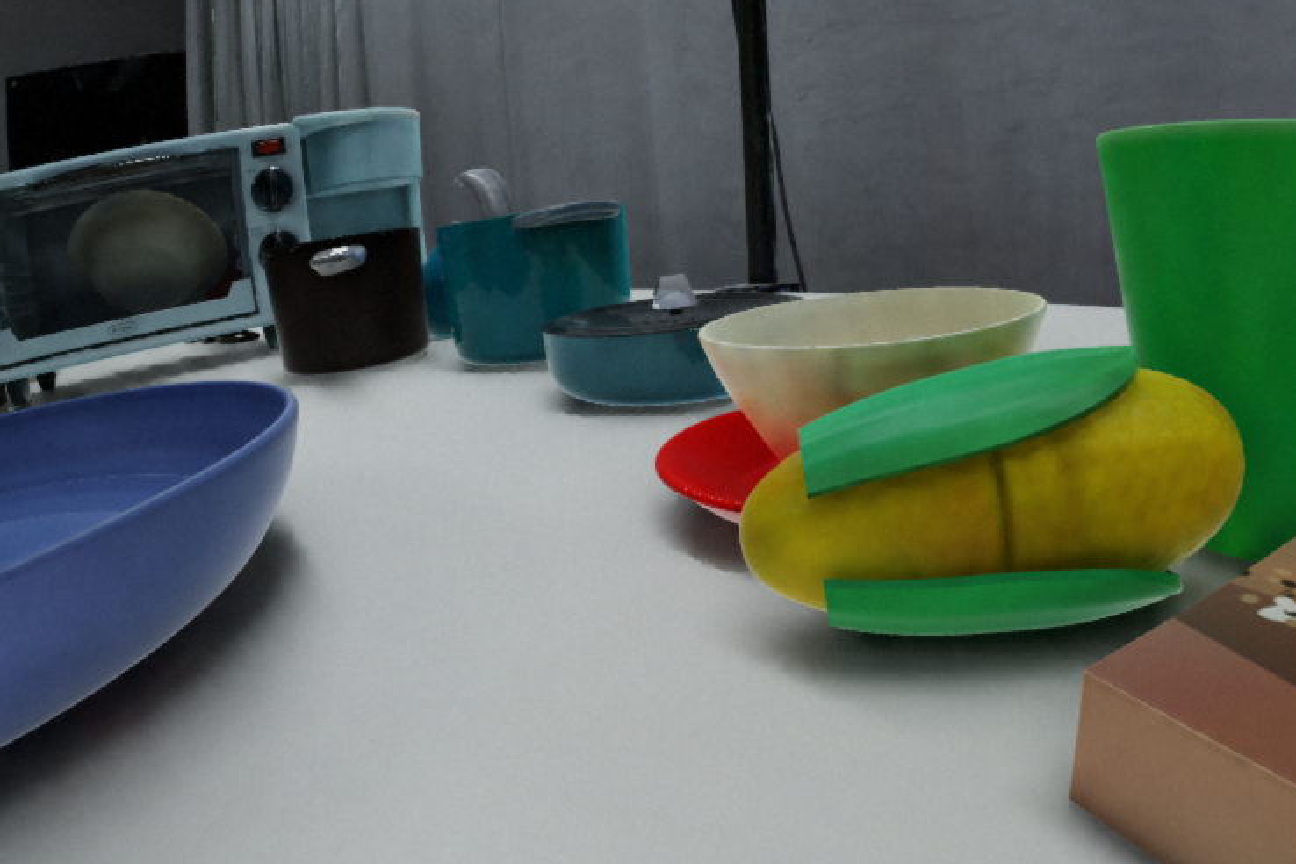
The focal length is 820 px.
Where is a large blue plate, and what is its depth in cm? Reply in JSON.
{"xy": [0, 583], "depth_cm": 7.8}
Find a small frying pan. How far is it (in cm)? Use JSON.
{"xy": [603, 381], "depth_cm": 30.4}
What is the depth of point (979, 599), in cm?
10.9
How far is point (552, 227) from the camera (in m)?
0.417
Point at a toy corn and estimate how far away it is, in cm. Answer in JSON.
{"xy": [1066, 510], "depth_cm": 10.7}
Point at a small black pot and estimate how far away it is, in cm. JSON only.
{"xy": [324, 301], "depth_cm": 47.2}
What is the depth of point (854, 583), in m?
0.115
